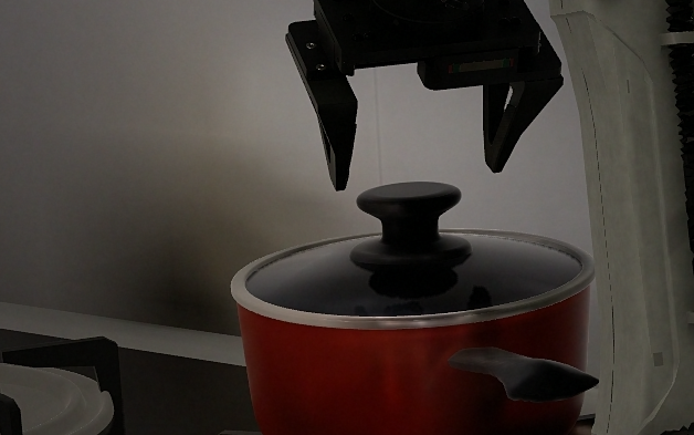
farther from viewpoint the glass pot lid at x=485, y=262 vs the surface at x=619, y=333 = glass pot lid at x=485, y=262
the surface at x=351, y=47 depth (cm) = 128
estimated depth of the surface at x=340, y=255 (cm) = 139
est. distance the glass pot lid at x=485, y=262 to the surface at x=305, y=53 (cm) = 15
